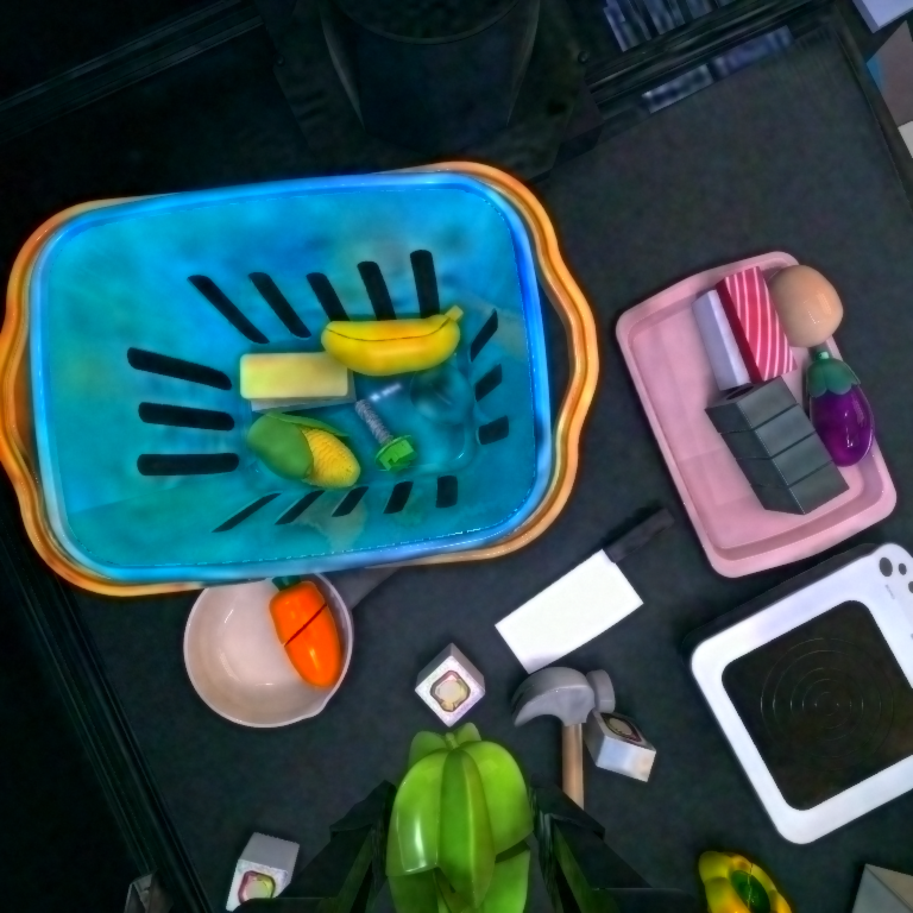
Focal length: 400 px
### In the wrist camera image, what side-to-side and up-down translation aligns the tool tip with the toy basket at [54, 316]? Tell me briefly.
Approximately 195 millimeters to the left and 196 millimeters up.

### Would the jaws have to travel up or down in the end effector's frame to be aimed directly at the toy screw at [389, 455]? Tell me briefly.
Shift up.

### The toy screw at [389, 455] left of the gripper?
yep

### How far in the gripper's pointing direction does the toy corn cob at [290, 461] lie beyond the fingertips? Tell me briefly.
101 millimeters ahead.

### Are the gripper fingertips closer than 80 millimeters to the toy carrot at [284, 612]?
nope

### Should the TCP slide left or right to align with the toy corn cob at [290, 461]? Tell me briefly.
Left, no doubt.

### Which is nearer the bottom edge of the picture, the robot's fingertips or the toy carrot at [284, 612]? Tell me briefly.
The robot's fingertips are closer to the bottom edge than the toy carrot at [284, 612].

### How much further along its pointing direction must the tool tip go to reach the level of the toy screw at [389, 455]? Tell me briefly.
Close to 120 millimeters.

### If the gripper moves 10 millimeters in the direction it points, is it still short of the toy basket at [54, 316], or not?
yep

